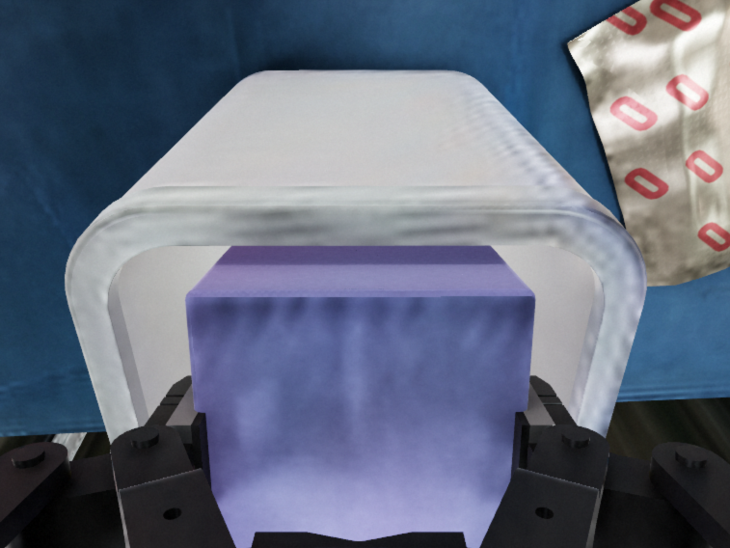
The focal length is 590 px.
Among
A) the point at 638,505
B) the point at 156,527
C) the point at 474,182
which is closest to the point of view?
the point at 156,527

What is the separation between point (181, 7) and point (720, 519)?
0.886ft

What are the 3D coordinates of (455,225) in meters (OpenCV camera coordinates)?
(0.020, -0.011, 0.131)

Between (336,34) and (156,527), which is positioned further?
(336,34)

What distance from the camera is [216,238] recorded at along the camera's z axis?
0.132 meters

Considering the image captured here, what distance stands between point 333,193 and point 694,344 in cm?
31.3

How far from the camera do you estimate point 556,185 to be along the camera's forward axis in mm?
142

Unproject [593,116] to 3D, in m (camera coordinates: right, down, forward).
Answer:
(0.110, -0.076, 0.287)

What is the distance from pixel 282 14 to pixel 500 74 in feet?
0.342

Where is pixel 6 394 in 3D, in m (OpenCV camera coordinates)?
(-0.229, 0.077, 0.379)

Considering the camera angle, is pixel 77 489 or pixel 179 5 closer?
pixel 77 489

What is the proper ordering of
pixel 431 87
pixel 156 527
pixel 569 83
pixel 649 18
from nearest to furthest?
pixel 156 527 → pixel 431 87 → pixel 649 18 → pixel 569 83

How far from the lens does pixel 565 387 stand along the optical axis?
0.622 feet

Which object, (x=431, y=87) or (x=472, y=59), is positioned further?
(x=472, y=59)

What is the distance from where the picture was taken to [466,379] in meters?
0.120

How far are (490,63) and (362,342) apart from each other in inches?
8.00

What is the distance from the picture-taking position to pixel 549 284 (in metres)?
0.203

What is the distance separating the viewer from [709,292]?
342 millimetres

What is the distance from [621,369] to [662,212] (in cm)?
18.3

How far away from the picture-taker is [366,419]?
12.2 cm

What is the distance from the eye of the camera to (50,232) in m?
0.321

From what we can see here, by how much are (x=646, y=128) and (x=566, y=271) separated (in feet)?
0.440

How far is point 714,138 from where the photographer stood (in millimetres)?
278
